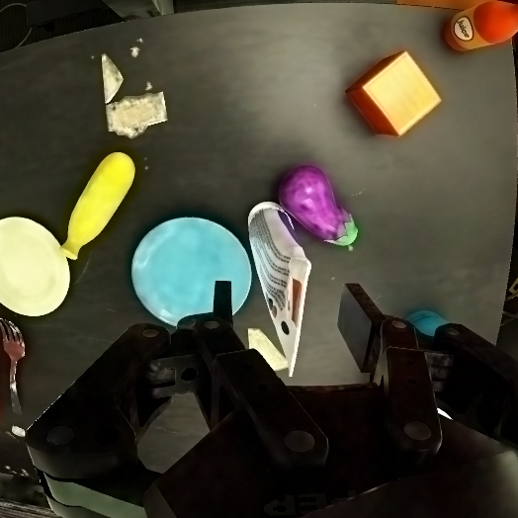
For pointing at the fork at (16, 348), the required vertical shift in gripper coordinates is down.
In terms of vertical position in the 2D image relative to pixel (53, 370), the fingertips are further up.
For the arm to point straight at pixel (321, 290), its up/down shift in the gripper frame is 66 millimetres down.
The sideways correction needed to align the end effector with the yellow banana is 134 millimetres to the left.
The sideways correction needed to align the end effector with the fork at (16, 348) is 241 millimetres to the left.
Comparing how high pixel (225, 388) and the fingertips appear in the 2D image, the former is lower.
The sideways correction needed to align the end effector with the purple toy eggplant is 32 millimetres to the right.
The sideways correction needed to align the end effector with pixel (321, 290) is 59 millimetres to the right.
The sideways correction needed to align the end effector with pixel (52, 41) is 169 millimetres to the left.
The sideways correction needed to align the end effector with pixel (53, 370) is 202 millimetres to the left.
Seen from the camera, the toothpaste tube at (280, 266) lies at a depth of 191 millimetres.
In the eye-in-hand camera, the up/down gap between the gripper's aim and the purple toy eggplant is 16 millimetres up.
